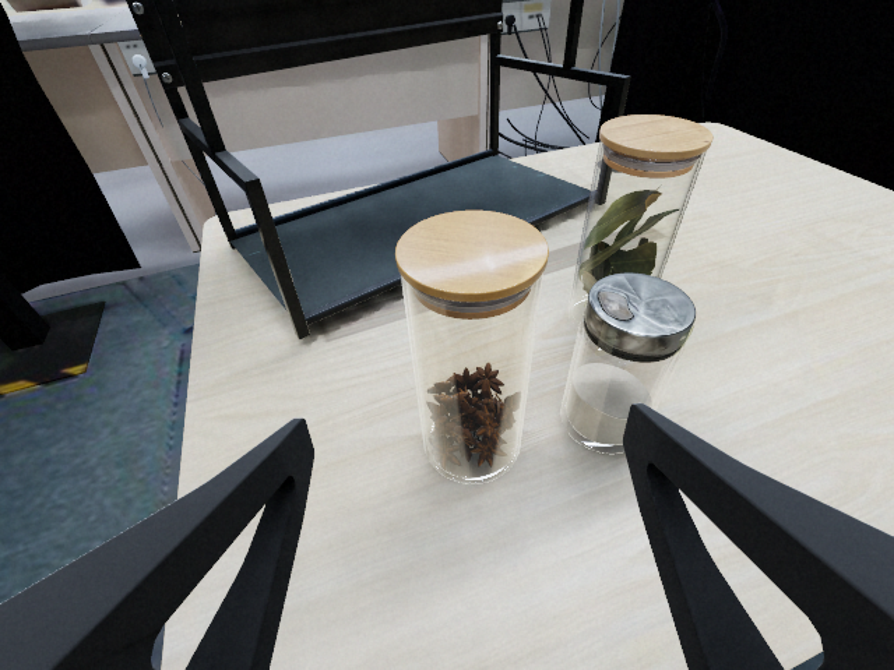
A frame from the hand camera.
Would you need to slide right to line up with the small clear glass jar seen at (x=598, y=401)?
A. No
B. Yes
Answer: B
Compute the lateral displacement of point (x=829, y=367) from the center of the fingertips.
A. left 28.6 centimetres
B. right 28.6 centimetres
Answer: B
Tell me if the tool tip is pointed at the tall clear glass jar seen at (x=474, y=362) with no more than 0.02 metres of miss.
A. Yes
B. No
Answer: B
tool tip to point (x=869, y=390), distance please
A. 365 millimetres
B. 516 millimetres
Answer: A
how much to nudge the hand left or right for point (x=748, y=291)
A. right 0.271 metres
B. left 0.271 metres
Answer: A
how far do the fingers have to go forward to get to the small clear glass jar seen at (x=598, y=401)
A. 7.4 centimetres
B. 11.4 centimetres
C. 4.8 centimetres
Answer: B
